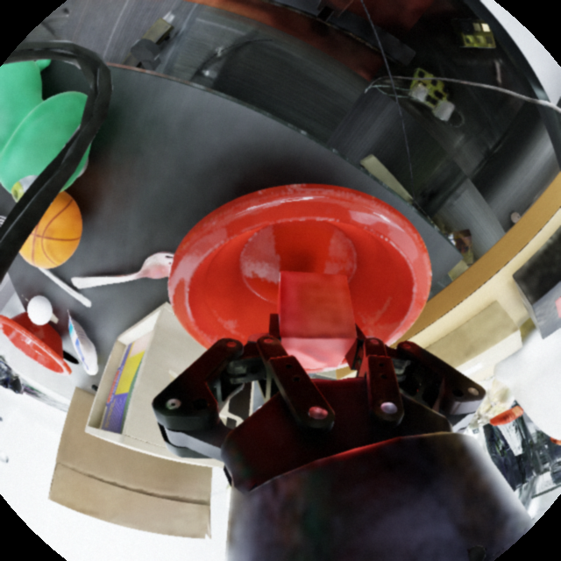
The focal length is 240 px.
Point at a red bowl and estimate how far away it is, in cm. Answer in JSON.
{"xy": [49, 357], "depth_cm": 30.6}
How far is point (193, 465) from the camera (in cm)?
58.1
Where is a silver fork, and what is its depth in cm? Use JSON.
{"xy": [159, 270], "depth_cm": 19.0}
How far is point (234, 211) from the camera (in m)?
0.10
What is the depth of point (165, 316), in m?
0.21
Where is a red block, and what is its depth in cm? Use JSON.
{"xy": [330, 334], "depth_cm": 13.4}
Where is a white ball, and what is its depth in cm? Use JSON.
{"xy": [36, 309], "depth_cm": 19.9}
